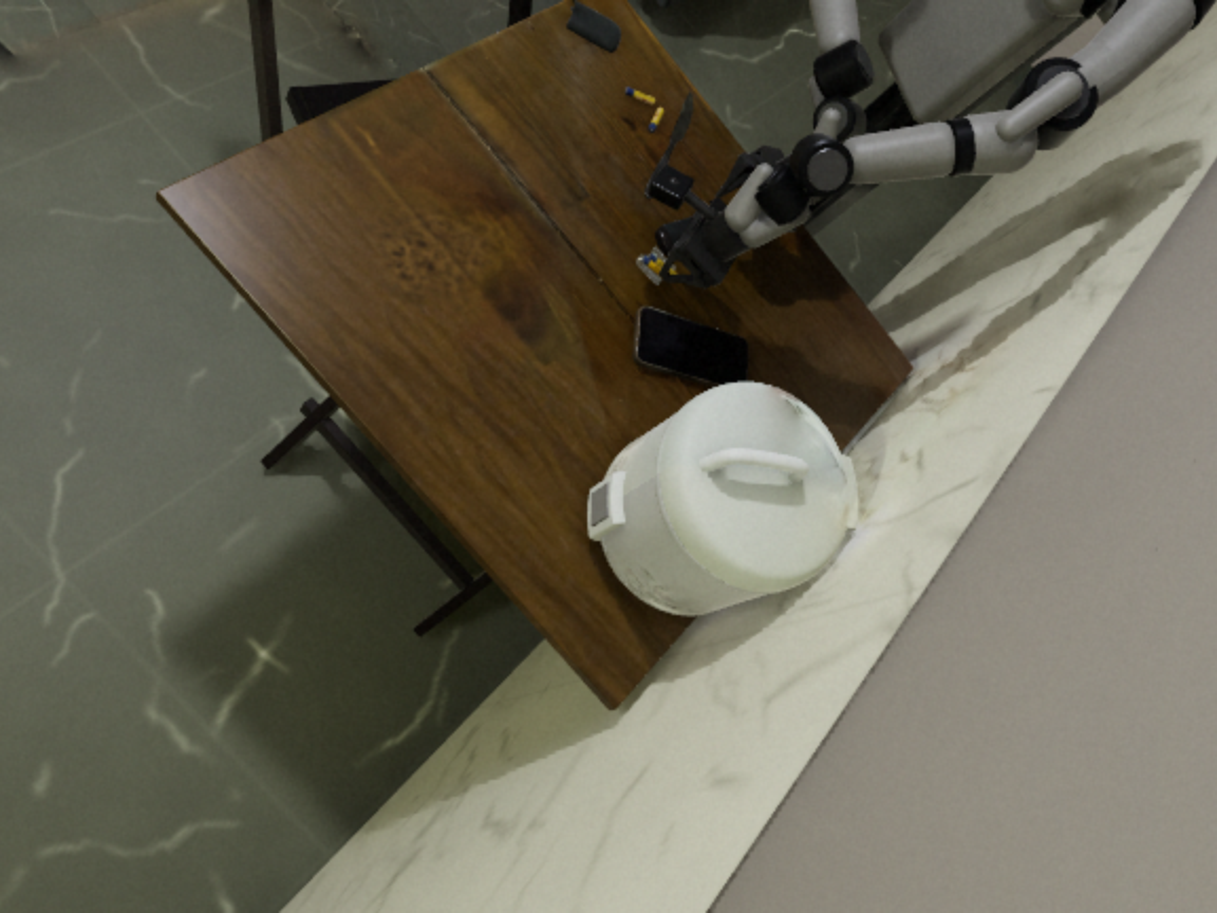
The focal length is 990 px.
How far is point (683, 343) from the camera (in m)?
1.297
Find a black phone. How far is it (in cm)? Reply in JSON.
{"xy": [664, 343], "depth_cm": 128.1}
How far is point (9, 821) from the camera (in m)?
1.403
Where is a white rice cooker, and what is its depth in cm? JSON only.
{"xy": [744, 453], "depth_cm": 96.5}
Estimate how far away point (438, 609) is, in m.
1.729
